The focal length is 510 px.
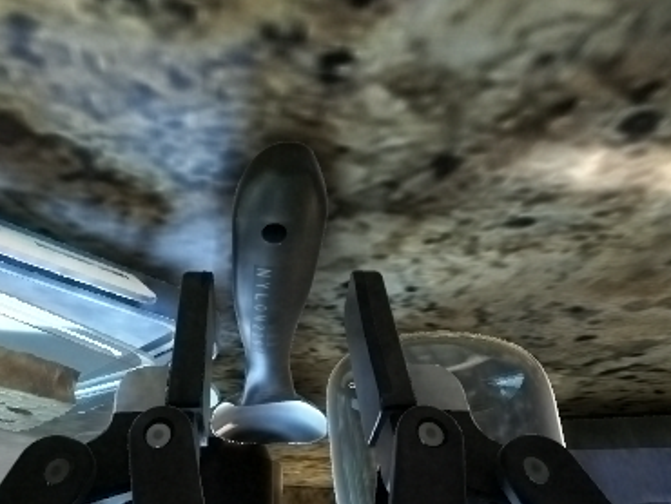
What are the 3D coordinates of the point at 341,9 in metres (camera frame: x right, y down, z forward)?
(0.001, -0.040, 0.085)

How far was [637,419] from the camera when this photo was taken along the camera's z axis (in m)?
0.276

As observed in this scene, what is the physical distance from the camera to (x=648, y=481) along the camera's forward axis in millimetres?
258

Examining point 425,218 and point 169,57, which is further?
point 425,218

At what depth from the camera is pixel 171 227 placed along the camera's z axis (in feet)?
0.448

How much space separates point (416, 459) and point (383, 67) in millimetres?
72

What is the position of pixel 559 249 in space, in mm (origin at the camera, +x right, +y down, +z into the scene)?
(61, -1, 156)

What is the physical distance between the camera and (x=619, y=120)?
0.371 feet

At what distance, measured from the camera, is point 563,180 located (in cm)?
12.9

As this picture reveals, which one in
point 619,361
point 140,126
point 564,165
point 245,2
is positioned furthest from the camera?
point 619,361

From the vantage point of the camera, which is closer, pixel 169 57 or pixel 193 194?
pixel 169 57

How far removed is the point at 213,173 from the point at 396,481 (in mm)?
75

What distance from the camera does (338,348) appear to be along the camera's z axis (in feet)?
0.719

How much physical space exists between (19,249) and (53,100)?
0.036 m

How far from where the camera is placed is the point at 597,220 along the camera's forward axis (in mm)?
144

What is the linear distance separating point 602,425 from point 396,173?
216 mm

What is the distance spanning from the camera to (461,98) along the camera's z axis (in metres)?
0.104
